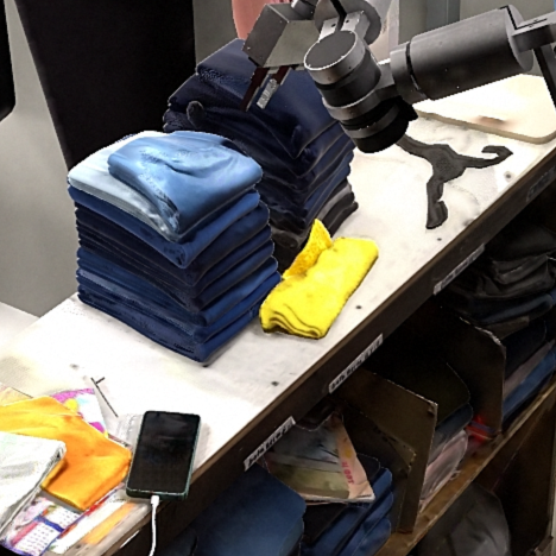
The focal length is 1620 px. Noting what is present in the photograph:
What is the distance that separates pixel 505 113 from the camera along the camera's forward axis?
9.270 feet

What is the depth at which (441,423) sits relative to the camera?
281.7 cm

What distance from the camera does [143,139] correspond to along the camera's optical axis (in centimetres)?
226.9

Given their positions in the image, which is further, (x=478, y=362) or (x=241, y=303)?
(x=478, y=362)

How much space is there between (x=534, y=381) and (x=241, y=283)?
89.1 centimetres

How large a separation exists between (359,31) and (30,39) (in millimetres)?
1411

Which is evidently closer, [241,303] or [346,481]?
[241,303]

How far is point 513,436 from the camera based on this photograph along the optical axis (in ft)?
10.79

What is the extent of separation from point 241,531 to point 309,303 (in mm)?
357

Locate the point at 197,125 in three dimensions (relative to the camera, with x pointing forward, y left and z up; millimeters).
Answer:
(2346, 116, 221)

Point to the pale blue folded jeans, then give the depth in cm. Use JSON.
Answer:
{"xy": [89, 177], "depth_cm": 224.0}

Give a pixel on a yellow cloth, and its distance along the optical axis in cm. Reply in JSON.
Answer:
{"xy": [313, 301], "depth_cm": 236.4}

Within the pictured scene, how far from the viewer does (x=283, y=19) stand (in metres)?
2.13

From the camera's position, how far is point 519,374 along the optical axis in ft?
9.72

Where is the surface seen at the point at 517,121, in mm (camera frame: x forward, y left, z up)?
(2799, -412, 269)

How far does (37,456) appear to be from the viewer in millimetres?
2042

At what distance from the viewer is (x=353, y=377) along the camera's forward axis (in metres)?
2.74

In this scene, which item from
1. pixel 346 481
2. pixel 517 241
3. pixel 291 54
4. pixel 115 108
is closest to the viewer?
pixel 291 54

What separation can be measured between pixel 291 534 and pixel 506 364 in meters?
0.63
